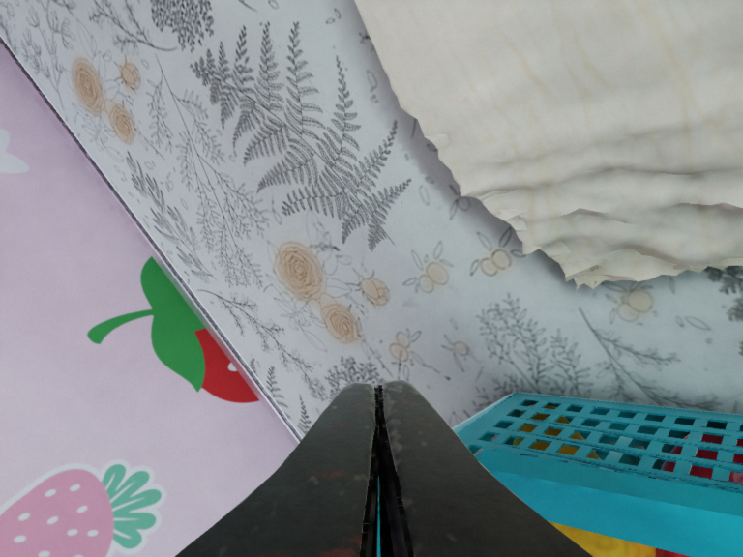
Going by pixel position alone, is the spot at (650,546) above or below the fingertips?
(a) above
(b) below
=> b
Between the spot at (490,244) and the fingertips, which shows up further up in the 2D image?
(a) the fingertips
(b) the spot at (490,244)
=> b
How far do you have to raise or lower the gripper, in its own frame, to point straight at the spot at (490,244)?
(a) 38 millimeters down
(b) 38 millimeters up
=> a
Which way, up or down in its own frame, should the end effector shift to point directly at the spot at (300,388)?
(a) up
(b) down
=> b
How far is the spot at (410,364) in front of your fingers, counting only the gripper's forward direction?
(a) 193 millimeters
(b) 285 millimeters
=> a
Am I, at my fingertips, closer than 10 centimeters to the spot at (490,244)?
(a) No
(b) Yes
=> a
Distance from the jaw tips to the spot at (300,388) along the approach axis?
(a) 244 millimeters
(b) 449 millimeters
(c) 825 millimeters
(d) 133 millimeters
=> a
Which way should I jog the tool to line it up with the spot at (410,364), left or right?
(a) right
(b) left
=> a
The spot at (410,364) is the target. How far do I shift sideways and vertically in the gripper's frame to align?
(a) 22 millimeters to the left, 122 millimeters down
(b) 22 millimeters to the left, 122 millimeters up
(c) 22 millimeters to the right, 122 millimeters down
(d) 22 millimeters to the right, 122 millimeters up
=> c
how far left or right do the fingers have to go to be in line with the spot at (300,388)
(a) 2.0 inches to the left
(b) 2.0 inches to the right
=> a
